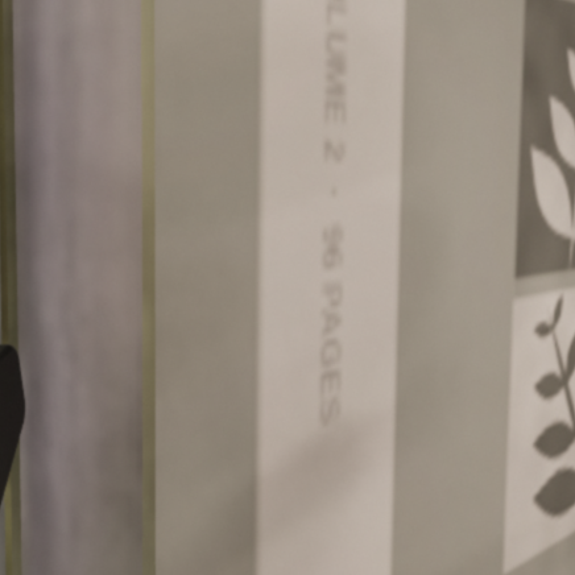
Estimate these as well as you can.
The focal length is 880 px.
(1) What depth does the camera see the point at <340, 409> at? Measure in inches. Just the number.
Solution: 5.1
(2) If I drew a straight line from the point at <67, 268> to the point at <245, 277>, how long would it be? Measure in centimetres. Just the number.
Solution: 2.5
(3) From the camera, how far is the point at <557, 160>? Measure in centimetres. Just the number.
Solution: 16.8
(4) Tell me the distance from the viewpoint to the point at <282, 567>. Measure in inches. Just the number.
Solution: 4.9
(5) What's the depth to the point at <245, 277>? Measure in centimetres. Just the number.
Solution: 11.3
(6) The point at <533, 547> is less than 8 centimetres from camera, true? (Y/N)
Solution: N
